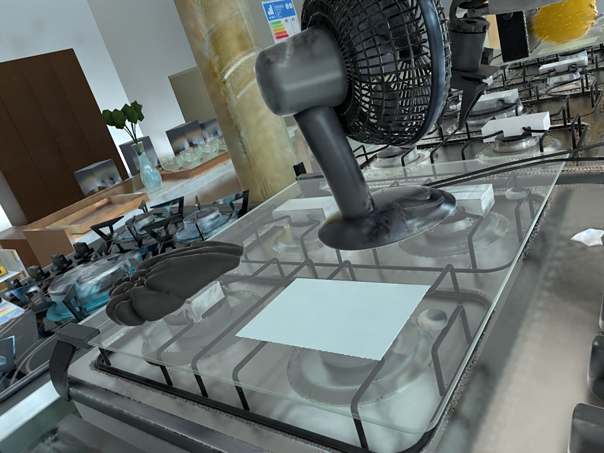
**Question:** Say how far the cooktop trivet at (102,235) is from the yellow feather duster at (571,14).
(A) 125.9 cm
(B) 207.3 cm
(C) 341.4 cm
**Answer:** (A) 125.9 cm

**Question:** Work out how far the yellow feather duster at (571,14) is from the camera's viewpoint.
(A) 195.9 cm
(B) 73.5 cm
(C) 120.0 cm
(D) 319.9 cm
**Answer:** (C) 120.0 cm

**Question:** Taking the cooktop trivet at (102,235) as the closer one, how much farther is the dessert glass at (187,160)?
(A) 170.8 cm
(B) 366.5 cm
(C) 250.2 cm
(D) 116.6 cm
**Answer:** (D) 116.6 cm

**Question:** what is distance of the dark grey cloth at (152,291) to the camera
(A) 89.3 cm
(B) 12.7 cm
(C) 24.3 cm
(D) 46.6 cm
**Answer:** (D) 46.6 cm

